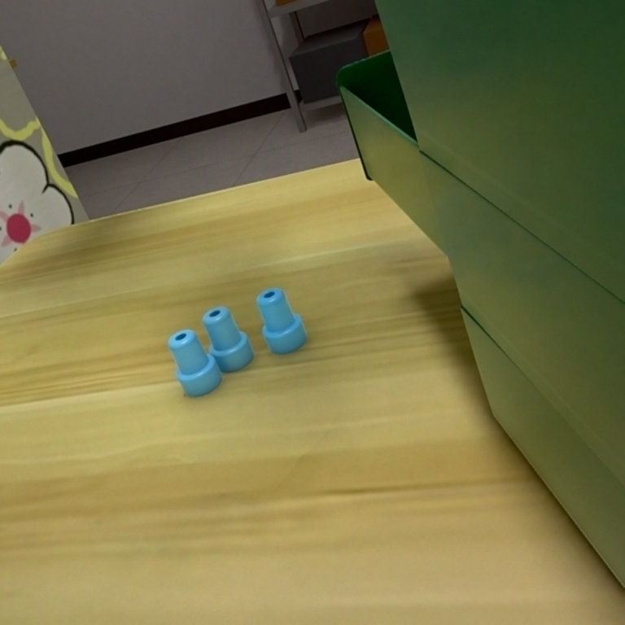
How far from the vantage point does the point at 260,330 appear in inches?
20.91

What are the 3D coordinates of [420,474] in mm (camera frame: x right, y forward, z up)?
(51, 365, -77)

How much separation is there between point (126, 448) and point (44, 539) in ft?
0.23

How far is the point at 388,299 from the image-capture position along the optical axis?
511mm

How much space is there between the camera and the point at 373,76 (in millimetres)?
445

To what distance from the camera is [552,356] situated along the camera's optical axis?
249mm

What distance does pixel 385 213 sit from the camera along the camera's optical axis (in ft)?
2.06

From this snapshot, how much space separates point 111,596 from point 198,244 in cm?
39.2

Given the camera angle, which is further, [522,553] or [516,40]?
[522,553]

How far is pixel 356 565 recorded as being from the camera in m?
0.33

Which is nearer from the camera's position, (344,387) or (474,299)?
(474,299)

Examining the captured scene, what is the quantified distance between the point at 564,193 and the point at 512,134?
27 mm

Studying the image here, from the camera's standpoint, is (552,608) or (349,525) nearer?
(552,608)

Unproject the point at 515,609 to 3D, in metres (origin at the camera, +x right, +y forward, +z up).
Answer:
(0.076, 0.289, -0.112)

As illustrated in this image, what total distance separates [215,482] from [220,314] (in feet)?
0.38

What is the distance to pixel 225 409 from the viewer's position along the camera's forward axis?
18.24 inches

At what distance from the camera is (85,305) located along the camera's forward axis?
0.67 meters
